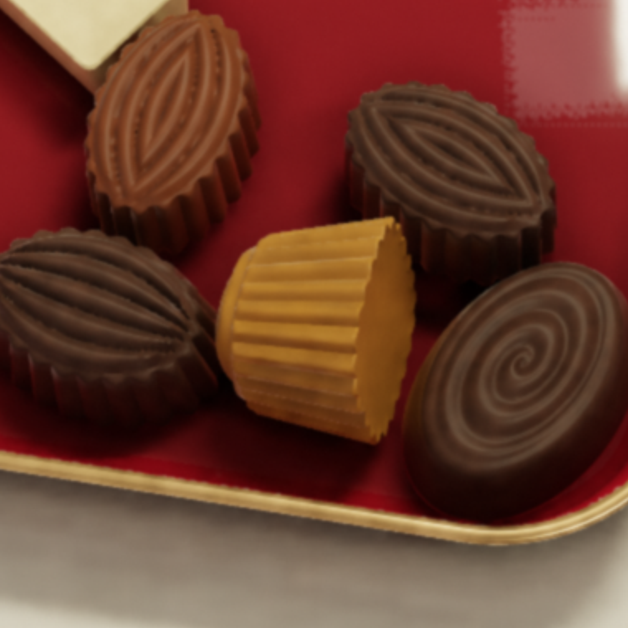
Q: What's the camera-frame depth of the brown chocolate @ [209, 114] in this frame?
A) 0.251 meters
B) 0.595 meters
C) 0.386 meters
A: C
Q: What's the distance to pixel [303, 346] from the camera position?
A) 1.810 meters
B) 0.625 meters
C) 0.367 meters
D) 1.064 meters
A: C
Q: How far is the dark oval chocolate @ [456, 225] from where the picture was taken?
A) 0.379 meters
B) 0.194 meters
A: A
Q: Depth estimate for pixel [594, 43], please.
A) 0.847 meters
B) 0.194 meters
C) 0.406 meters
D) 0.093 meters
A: C
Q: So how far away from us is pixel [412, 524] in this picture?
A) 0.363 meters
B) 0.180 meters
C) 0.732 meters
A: A
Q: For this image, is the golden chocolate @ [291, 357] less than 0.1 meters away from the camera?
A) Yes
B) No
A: B
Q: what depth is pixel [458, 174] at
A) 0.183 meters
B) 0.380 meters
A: B
